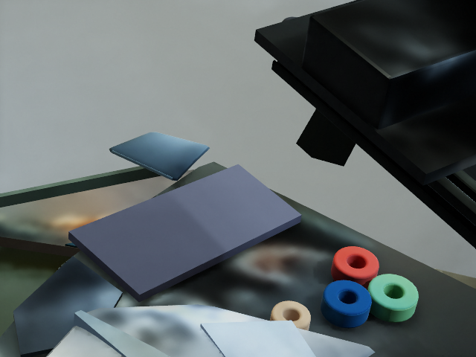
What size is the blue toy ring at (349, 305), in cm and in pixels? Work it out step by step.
Physical size ≈ 3.5 cm
Edge pixels: (322, 298), (369, 310)
Apparent size = √((369 - 322)² + (310 - 298)²) = 49 px
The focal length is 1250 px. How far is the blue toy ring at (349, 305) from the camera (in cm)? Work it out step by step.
Depth = focal length · physical size / apparent size = 1250 · 3.5 / 49 = 89.3 cm
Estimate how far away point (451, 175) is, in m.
0.676
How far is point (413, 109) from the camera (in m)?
0.690
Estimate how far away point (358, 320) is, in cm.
90.0
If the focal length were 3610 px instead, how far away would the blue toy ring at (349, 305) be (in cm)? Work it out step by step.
Depth = focal length · physical size / apparent size = 3610 · 3.5 / 49 = 257.9 cm
